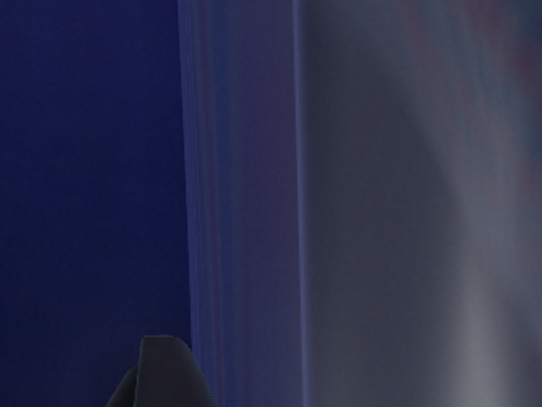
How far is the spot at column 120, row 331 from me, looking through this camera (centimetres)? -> 14.8 cm from the camera.
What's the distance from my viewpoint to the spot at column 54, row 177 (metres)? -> I'd say 0.150 m.
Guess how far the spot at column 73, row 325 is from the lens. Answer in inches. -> Close to 5.8 in.
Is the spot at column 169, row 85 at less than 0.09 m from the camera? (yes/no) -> no
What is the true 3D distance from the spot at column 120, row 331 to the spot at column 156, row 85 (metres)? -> Approximately 0.023 m.
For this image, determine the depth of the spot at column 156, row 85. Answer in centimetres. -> 15.1 cm from the camera.
